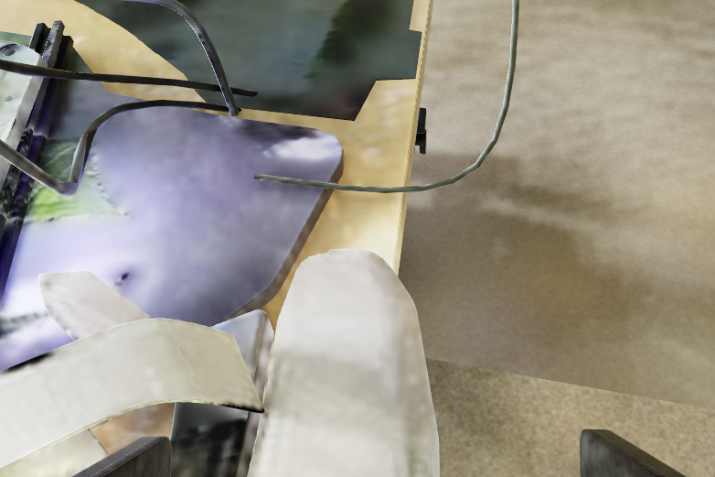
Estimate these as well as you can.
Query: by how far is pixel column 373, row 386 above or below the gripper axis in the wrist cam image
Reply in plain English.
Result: The gripper's vertical error to pixel column 373, row 386, expressed in its own frame, is 7 mm up.
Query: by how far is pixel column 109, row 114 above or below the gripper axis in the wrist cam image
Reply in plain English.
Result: The gripper's vertical error to pixel column 109, row 114, expressed in its own frame, is 142 mm up.
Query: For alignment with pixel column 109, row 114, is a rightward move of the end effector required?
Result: Nope
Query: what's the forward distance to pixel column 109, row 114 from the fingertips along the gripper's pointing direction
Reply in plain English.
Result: For the fingertips to be even with pixel column 109, row 114, the arm must advance 178 mm.
